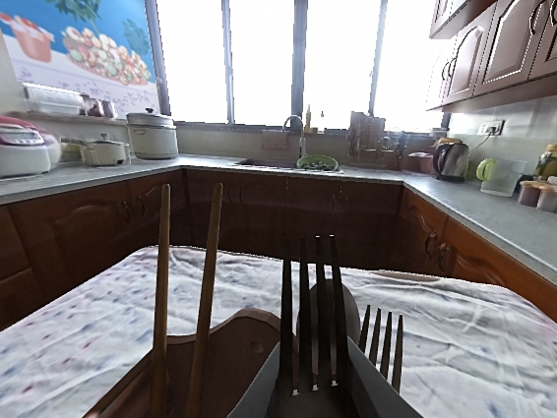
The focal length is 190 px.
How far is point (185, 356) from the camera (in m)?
0.114
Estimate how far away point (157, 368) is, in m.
0.109
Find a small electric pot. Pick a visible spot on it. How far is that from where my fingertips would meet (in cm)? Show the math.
Where the fingertips would meet: at (312, 353), depth ≈ 7.5 cm
Small electric pot: at (107, 153), depth ≈ 100.2 cm
Forward = object depth - fingertip depth = 100.2 - 7.5 = 92.7 cm
Right of the fingertips ≈ -103.7 cm
Down from the fingertips ≈ -26.1 cm
Distance = √(forward² + right² + down²) = √(92.7² + (-103.7)² + (-26.1)²) = 141.5 cm
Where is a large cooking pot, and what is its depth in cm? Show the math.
Location: (149, 140)
Edges: (151, 108), (151, 161)
Size in pixels = 161 - 108 = 53 px
True size ≈ 36.5 cm
Depth = focal length · true size / size in pixels = 190 · 36.5 / 53 = 130.8 cm
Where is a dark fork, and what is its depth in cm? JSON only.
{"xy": [324, 416], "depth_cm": 5.9}
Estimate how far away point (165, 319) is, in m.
0.115
